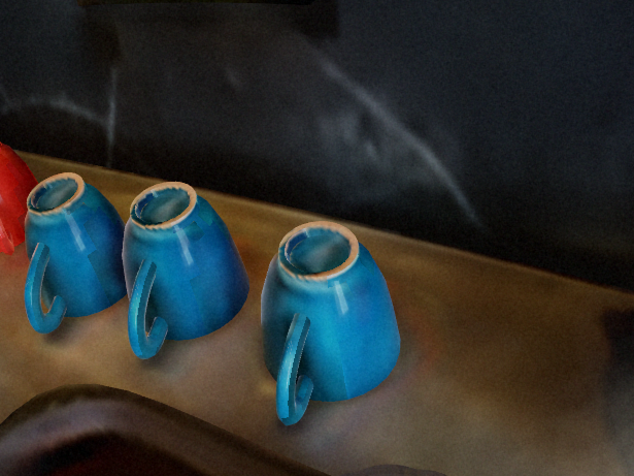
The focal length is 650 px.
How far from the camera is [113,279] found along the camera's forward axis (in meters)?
0.326

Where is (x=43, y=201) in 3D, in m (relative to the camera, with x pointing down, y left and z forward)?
(-0.021, 0.142, 0.317)

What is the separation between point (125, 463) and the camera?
253 mm

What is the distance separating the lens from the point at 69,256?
12.17 inches

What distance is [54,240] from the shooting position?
305 millimetres

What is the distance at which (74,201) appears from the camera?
1.009 feet

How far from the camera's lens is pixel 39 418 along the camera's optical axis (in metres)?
0.256

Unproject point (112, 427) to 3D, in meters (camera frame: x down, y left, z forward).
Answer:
(0.076, 0.087, 0.254)

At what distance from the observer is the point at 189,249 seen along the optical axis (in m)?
0.286

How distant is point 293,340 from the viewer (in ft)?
0.796
